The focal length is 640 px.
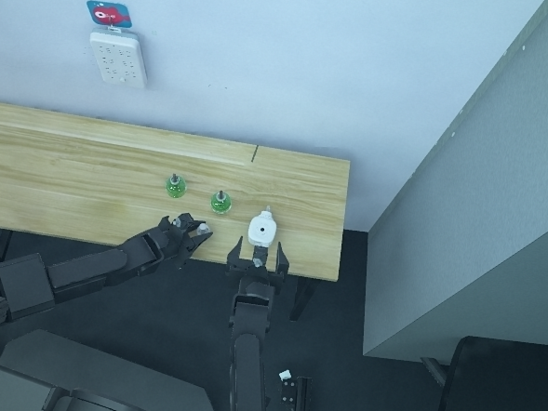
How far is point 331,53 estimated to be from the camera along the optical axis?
47.40 inches

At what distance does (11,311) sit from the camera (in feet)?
3.672

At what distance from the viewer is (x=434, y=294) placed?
1376 mm

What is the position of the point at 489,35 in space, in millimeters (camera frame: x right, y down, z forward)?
(376, -296, 1103)

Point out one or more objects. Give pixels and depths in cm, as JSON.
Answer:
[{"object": "green liquid bottle", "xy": [175, 190], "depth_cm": 143.3}, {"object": "white mosquito repellent heater", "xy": [264, 237], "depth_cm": 139.9}, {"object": "white power strip", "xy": [122, 59], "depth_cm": 122.9}]

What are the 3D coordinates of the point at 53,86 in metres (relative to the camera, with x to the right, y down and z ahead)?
(-0.498, -0.270, 1.440)

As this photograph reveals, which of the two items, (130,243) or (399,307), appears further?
(399,307)

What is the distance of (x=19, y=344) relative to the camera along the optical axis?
5.669ft

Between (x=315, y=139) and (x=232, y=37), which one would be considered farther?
(x=315, y=139)

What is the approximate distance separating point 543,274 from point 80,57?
0.986 metres

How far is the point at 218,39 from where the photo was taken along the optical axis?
1200 mm

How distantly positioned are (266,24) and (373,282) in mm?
1092

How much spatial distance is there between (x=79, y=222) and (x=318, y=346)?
0.938 meters

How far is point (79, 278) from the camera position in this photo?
1188 millimetres

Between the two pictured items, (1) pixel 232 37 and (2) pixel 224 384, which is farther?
(2) pixel 224 384

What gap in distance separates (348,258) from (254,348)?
1099 mm

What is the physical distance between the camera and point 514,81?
1087 millimetres

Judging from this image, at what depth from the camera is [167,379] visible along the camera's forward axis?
1.728 m
